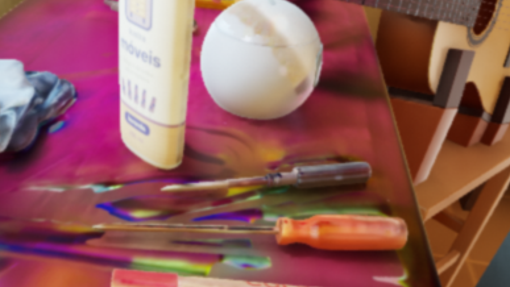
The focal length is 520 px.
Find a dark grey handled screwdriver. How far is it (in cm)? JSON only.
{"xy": [303, 181], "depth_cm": 37.0}
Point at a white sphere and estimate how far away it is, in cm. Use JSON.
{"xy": [255, 57], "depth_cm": 41.0}
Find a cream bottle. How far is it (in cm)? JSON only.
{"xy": [160, 49], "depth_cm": 32.8}
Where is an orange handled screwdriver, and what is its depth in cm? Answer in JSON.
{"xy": [388, 232], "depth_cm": 31.8}
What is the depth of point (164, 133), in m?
0.36
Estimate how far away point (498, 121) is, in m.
1.03
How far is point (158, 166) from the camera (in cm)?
38.5
